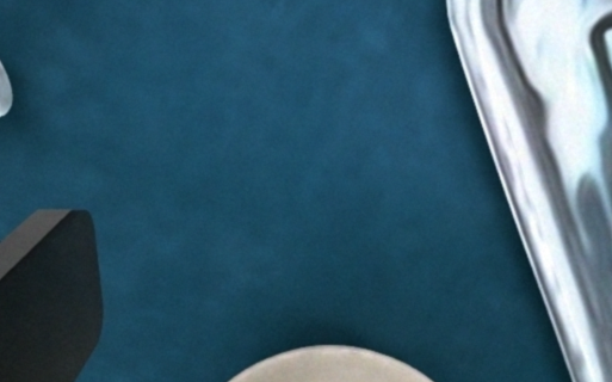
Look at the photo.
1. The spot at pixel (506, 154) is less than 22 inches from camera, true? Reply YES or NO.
YES
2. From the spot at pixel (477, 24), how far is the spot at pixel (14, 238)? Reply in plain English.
Between the spot at pixel (477, 24) and the spot at pixel (14, 238), the distance is 8.8 inches.
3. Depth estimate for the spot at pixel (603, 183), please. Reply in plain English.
The z-distance from the camera to the spot at pixel (603, 183) is 12.0 inches.
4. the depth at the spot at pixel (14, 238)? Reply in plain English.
As far as I can tell, the spot at pixel (14, 238) is 3.8 inches from the camera.
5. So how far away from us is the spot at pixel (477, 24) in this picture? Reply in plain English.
Relative to the camera, the spot at pixel (477, 24) sits at a depth of 11.0 inches.
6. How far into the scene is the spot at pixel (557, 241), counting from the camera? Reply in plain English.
The estimated depth of the spot at pixel (557, 241) from the camera is 11.9 inches.
